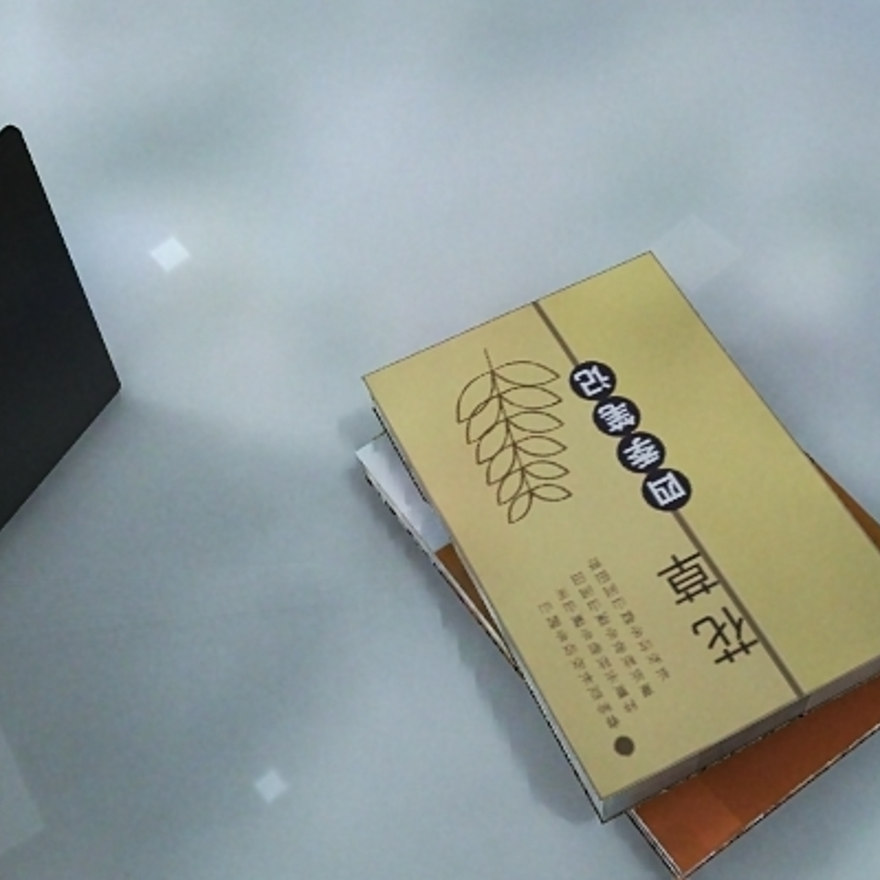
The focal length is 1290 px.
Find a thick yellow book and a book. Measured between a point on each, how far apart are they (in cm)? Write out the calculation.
Thick yellow book: at (601, 456), depth ≈ 51.9 cm
Book: at (705, 815), depth ≈ 47.4 cm
Gap in the image plane ≈ 13.5 cm
Depth gap = 51.9 - 47.4 = 4.5 cm
Distance = √(gap in the image plane² + depth gap²) = √(13.5² + 4.5²) = 14.2 cm
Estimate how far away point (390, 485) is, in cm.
55.5
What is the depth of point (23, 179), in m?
0.466
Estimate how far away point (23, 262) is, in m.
0.495
